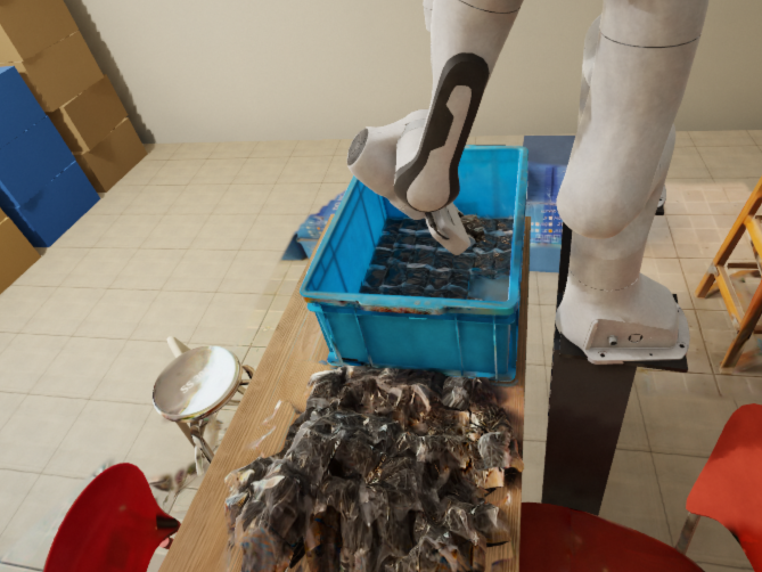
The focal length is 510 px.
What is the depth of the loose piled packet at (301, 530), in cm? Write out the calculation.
True size ~ 7.2 cm
Opposite edges: (273, 539), (318, 526)
Size in the image = sqrt((318 - 273)**2 + (539 - 526)**2) = 47 px
Depth = focal length * true size / size in the image = 510 * 7.2 / 47 = 78.1 cm
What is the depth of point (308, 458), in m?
0.898
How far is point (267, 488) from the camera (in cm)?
86.4
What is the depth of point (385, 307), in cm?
95.5
